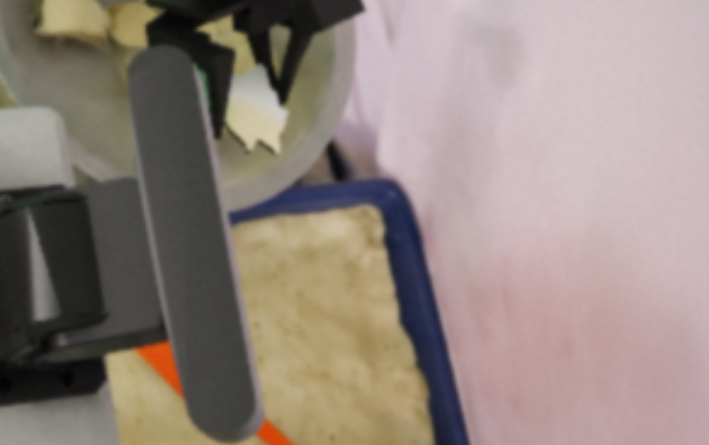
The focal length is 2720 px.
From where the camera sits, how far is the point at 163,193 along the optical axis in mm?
1191

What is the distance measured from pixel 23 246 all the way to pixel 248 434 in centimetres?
13.0

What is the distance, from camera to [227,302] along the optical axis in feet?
3.874

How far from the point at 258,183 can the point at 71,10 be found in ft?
0.707

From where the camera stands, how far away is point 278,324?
2.145 metres

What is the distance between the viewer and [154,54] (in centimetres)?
120.2

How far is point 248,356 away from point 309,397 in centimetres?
96.3

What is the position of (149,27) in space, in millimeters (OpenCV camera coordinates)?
(-138, -131, 1827)

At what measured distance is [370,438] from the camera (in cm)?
216.1

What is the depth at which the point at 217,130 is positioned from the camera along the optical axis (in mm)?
1845

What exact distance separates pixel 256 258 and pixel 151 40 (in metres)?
0.357

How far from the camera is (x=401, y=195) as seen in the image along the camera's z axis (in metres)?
2.194

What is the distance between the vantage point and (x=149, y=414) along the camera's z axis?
2066mm

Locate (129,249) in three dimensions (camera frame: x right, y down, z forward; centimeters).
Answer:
(-9.8, 1.2, 118.9)

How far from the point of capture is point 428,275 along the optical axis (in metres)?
2.187

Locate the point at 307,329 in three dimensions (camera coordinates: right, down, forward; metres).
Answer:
(-0.038, 0.085, 2.158)
